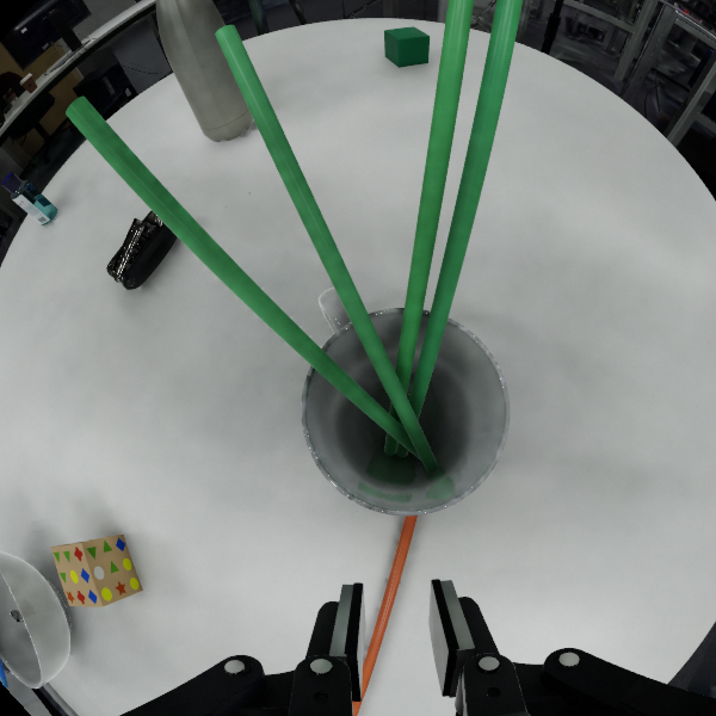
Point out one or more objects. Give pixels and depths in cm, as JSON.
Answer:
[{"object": "patterned cube", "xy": [79, 572], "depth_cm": 17.0}, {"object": "orange straw", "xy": [403, 536], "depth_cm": 20.5}, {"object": "green block", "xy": [411, 49], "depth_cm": 33.9}, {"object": "green straw", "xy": [483, 123], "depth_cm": 8.7}]

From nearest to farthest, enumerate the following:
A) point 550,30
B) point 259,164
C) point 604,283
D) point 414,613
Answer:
point 414,613 → point 604,283 → point 259,164 → point 550,30

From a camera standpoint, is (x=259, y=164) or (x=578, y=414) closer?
(x=578, y=414)

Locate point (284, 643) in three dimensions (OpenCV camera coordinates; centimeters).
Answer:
(-6.1, 21.6, 19.4)

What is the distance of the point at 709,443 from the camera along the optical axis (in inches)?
7.61

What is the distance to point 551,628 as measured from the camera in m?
0.175

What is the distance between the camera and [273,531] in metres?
0.221

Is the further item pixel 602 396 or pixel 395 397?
pixel 602 396

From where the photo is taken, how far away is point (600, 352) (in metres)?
0.232

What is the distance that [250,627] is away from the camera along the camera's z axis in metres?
0.200

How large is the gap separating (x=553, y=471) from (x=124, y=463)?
350 millimetres

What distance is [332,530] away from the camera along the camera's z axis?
0.218 meters

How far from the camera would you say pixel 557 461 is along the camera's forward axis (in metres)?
0.214

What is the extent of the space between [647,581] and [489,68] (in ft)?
1.177

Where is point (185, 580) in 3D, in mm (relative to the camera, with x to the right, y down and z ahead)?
(-143, 178, 214)

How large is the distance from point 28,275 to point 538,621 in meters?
0.730

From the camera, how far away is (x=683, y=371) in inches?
8.51

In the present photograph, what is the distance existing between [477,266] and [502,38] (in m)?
0.206
